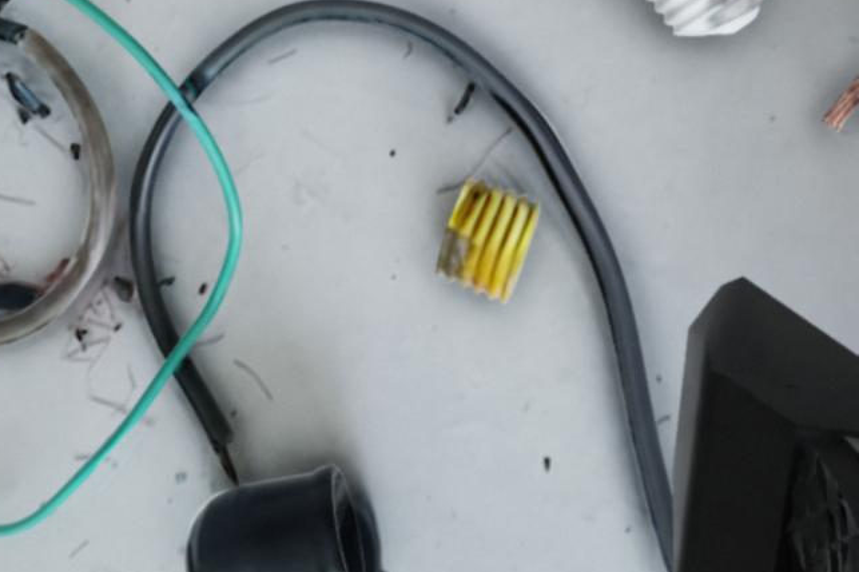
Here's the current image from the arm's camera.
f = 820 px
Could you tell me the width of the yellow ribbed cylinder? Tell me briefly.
From the image, the width of the yellow ribbed cylinder is estimated at 2.0 cm.
